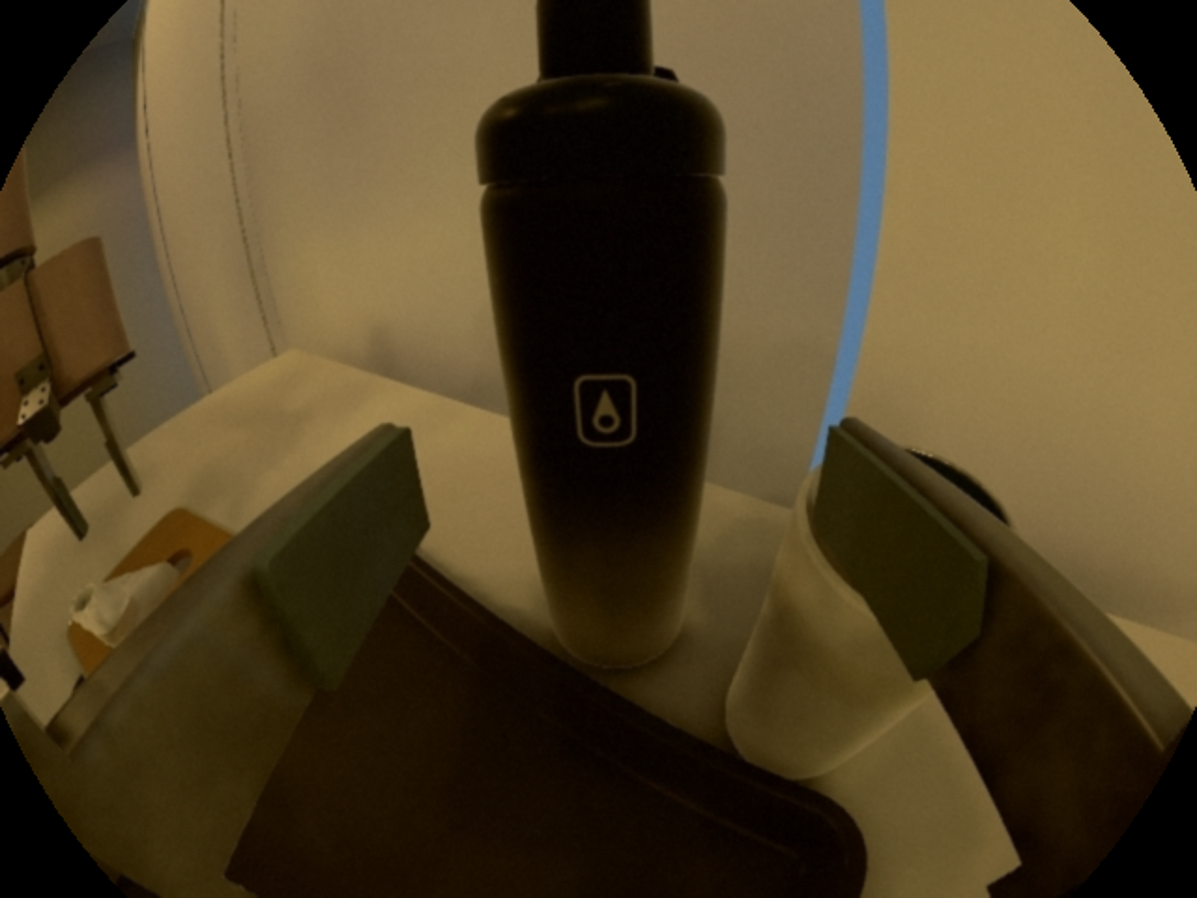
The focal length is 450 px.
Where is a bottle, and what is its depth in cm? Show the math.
Location: (603, 532)
Edge pixels: (508, 420), (712, 420)
Apparent size = 712 − 508 = 204 px
Real size ≈ 6.5 cm
Depth = focal length × real size / apparent size = 450 × 6.5 / 204 = 14.3 cm
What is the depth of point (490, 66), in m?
0.31
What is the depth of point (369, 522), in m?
0.06
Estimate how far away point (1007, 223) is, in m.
0.19
